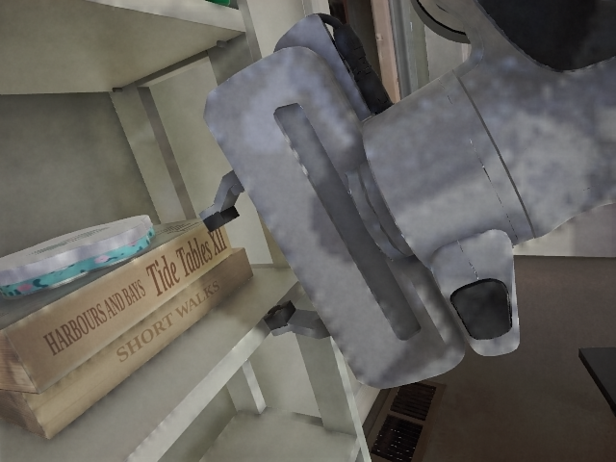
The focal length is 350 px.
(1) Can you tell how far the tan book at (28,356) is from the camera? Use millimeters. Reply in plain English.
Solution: Its depth is about 176 millimetres.
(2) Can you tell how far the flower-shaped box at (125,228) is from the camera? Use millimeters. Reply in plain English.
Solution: Its depth is about 252 millimetres.
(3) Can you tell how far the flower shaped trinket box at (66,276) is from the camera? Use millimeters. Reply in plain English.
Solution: Its depth is about 220 millimetres.
